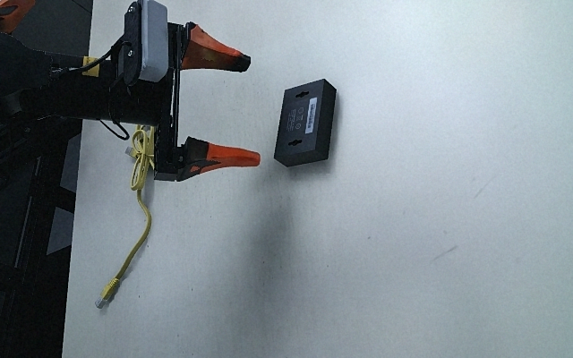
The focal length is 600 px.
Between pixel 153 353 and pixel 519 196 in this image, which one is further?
pixel 153 353

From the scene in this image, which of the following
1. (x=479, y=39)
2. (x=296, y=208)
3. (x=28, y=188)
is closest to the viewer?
(x=479, y=39)

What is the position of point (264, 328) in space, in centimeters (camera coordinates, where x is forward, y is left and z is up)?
(55.8, 2.1, -14.0)

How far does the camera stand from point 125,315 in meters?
0.69

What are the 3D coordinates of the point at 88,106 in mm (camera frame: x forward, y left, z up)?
(534, 177, 65)

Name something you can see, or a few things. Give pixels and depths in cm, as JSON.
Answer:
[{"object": "yellow cord", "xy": [104, 296], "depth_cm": 71.6}, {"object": "black network box", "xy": [307, 135], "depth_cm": 59.2}]

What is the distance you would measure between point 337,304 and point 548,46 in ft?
0.92

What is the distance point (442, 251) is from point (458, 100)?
13.9 cm

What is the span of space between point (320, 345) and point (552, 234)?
210 mm

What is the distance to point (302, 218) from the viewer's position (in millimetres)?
584

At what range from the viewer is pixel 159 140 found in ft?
1.78

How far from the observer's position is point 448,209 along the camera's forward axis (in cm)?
49.0

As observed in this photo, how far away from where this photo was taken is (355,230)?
53.9 cm

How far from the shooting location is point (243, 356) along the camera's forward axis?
1.837 ft

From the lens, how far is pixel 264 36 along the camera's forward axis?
74.2 centimetres

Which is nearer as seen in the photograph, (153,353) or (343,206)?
(343,206)

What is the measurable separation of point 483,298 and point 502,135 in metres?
0.14

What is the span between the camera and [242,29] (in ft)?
2.55
